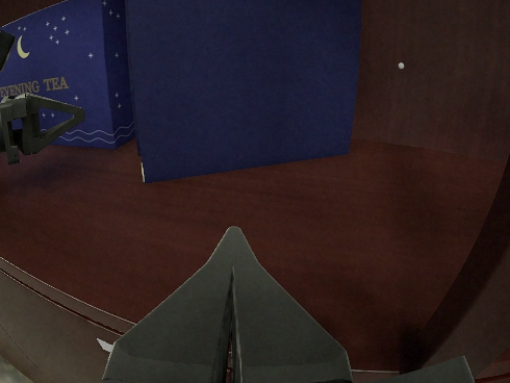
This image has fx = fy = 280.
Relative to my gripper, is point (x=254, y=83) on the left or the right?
right
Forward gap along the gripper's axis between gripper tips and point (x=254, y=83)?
approximately 209 mm
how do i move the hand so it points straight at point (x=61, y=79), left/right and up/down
left: 262 mm, up: 24 mm
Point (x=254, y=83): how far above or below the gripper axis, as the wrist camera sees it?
up: 22 mm
